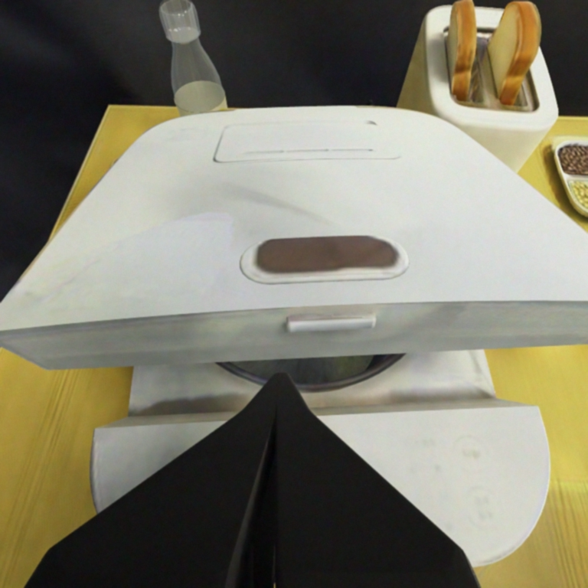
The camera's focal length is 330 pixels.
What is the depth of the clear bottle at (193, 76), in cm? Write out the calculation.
Actual span ≈ 5.6 cm
Edge pixels: (171, 79), (217, 73)
Span in pixels = sqrt((217 - 171)^2 + (79 - 73)^2) = 46 px
Depth = focal length * actual span / span in pixels = 330 * 5.6 / 46 = 40.2 cm
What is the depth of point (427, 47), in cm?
36.5
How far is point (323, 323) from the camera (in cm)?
10.7
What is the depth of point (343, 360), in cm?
31.4
